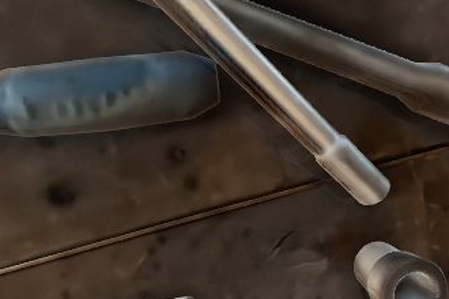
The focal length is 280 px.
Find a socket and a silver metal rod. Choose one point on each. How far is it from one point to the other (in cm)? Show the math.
Socket: at (402, 292), depth ≈ 14.4 cm
Silver metal rod: at (211, 18), depth ≈ 10.2 cm
Difference in the image plane ≈ 14.7 cm
Depth difference = 14.4 - 10.2 = 4.2 cm
Distance = √(difference in the image plane² + depth difference²) = √(14.7² + 4.2²) = 15.3 cm
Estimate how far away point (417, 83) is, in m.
0.132
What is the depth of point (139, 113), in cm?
12.8
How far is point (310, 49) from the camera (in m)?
0.133
